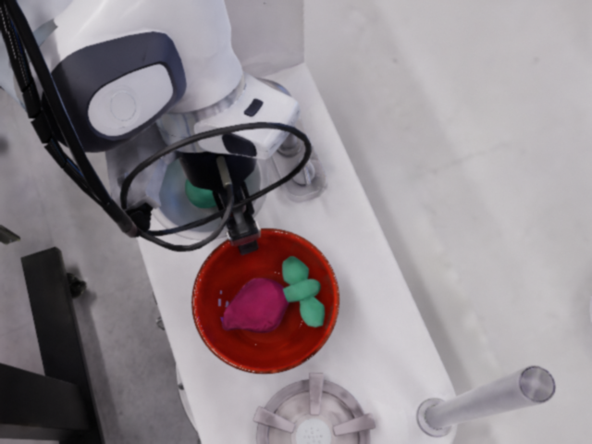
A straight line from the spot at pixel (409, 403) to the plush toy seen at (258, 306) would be 22.5 cm long.
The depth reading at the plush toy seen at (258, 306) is 69.9 cm.
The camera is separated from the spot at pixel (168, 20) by 47.6 cm.
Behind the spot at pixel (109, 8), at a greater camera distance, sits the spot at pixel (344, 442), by 29.0 cm.
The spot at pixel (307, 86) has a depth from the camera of 91.3 cm.
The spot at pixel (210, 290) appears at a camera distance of 72.6 cm.
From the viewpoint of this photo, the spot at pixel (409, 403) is 76.8 cm away.
